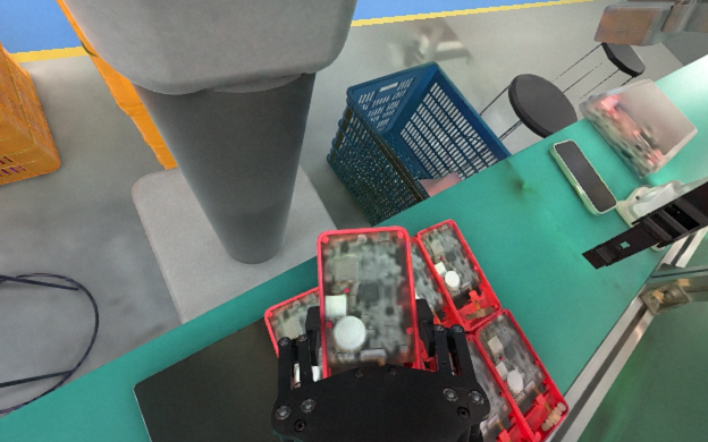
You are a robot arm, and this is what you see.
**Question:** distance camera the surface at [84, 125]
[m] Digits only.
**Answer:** 0.99

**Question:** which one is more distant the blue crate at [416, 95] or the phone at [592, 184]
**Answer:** blue crate

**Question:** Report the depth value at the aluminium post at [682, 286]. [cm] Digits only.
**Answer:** 42

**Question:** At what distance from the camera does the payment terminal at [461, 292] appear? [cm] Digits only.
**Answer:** 32

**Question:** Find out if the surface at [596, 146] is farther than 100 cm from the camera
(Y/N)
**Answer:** N

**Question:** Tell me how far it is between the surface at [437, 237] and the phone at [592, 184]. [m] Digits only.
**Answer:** 0.39

